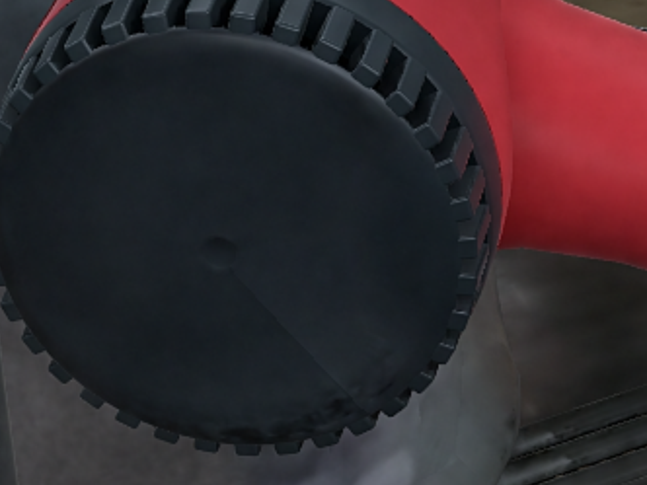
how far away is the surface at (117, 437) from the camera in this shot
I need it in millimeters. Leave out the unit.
1731
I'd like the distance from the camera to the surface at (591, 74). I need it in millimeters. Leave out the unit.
408
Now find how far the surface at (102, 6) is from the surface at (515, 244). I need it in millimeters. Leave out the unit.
77
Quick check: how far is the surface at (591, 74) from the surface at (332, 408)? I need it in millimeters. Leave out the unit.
63
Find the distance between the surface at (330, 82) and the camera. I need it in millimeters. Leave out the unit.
369
